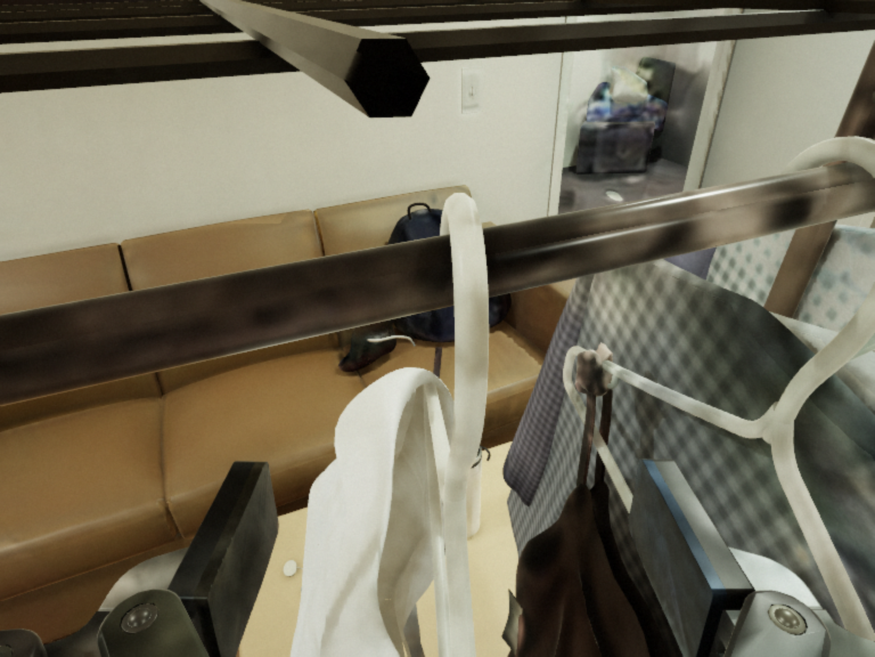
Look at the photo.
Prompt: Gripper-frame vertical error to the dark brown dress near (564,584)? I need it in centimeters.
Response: down: 26.9

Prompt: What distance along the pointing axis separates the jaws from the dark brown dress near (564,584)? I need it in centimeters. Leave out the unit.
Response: 18.9

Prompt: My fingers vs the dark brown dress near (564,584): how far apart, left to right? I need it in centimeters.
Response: right: 9.5

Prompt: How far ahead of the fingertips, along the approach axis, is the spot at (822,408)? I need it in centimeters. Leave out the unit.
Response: 9.7

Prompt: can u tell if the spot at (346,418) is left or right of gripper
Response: left

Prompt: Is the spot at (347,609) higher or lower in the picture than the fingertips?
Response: lower

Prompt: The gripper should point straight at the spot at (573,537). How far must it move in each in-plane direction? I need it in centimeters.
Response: right: 9.9 / down: 22.6

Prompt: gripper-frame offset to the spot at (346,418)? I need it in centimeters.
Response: left: 5.2 / down: 7.4 / forward: 12.8

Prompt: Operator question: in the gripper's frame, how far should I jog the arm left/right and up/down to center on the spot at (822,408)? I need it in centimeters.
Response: right: 17.3 / down: 4.9

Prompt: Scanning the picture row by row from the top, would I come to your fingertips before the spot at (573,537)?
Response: yes

